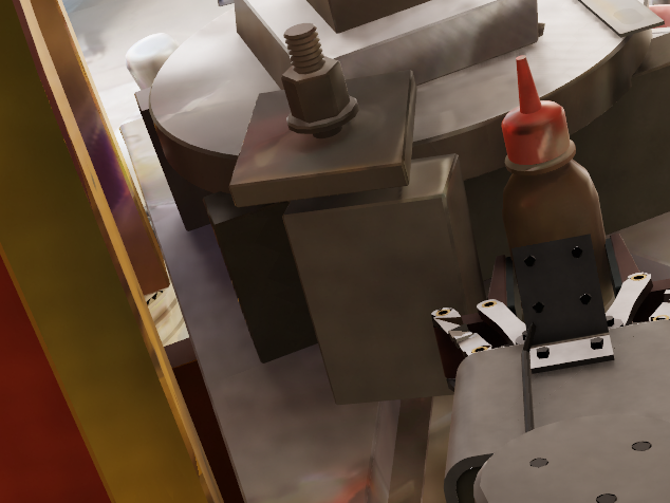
which is deeper the spot at pixel (x=525, y=393) or the spot at pixel (x=612, y=500)
Answer in a sentence.
In terms of distance to the camera, between the spot at pixel (x=525, y=393) and the spot at pixel (x=612, y=500) the larger belongs to the spot at pixel (x=525, y=393).
Work out how far the spot at pixel (x=508, y=450) is from the camera's viewpoint. [meters] Answer in a sentence.
From the look of it, the spot at pixel (x=508, y=450) is 0.255 m from the camera.
Work out how far the spot at pixel (x=591, y=338) is from the camera's viewpoint. [meters] Answer in a sentence.
The estimated depth of the spot at pixel (x=591, y=338) from the camera is 0.439 m.
